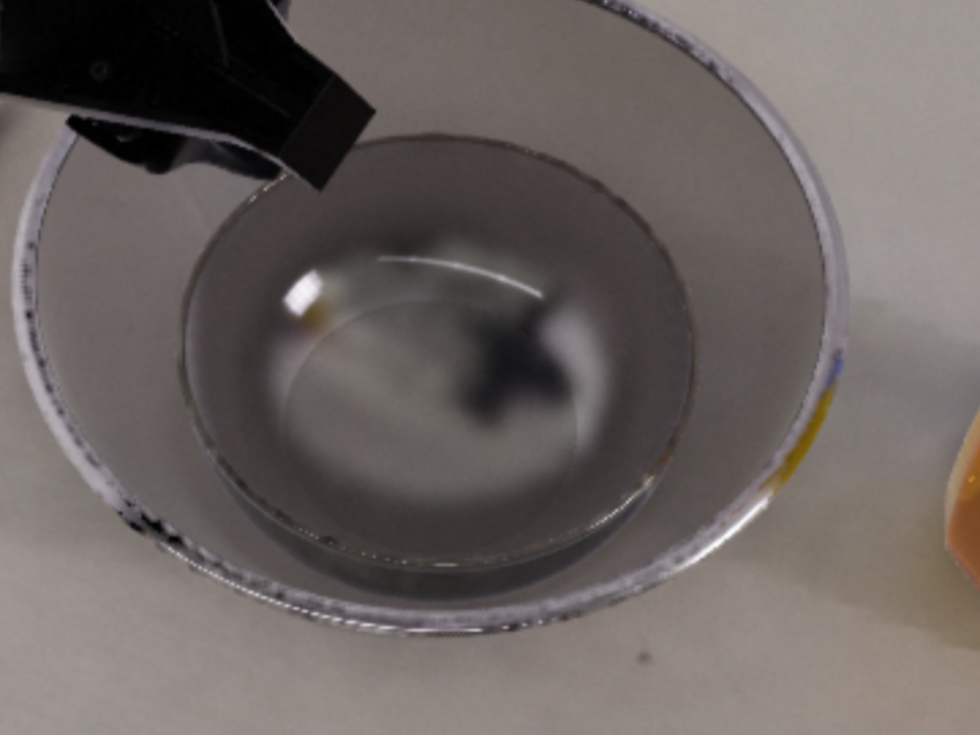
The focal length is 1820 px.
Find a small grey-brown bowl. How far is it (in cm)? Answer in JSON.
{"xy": [521, 377], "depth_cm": 52.0}
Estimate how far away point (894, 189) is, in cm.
58.4
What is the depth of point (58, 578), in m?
0.517
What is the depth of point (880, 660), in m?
0.490
